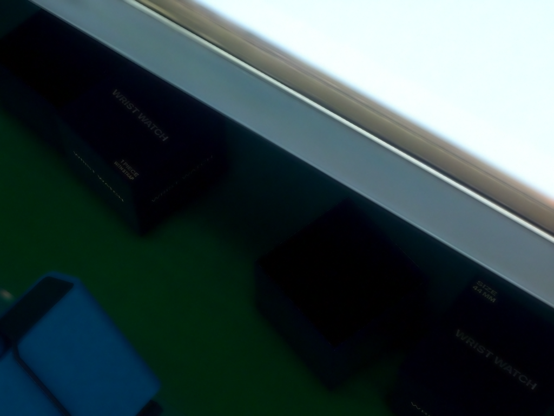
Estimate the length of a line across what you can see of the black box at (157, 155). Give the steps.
Physical size ≈ 11.5 cm
Endpoints: (101, 81), (190, 199)
Apparent size = √((190 − 101)² + (199 − 81)²) = 148 px
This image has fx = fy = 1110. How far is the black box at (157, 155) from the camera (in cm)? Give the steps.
Distance = focal length × physical size ÷ apparent size = 1110 × 11.5 ÷ 148 = 86.2 cm
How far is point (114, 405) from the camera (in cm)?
62.3
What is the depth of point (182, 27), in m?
0.419
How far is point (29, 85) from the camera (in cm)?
87.5
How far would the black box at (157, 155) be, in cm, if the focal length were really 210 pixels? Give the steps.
Distance = focal length × physical size ÷ apparent size = 210 × 11.5 ÷ 148 = 16.3 cm
